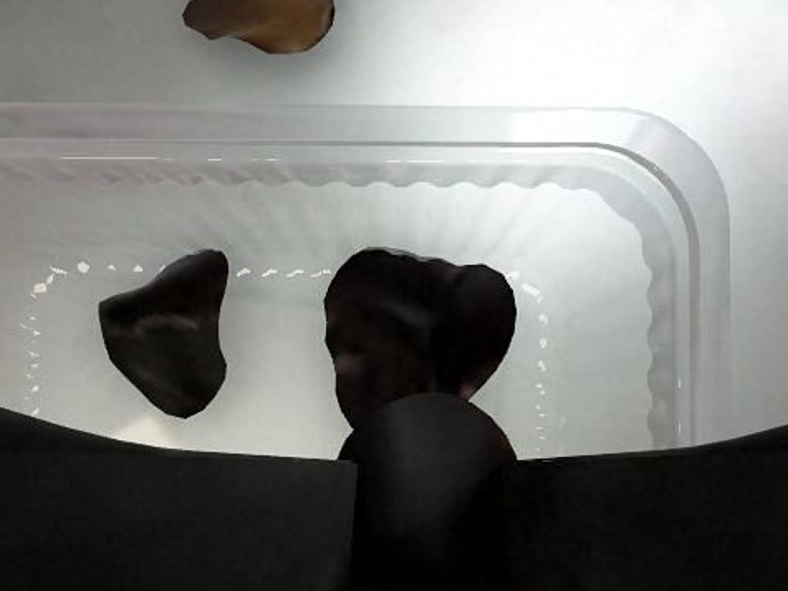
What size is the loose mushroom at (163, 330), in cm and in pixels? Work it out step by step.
Actual span ≈ 3.4 cm
Edges: (163, 270), (163, 412)
Span in pixels = 412 - 270 = 142 px
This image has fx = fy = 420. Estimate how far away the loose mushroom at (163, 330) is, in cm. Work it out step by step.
Distance = focal length * actual span / span in pixels = 420 * 3.4 / 142 = 10.1 cm
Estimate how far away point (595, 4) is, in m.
0.110
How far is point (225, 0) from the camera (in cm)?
10.6
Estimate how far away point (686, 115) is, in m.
0.110
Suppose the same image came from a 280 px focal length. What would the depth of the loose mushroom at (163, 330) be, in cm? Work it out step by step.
Distance = focal length * actual span / span in pixels = 280 * 3.4 / 142 = 6.7 cm
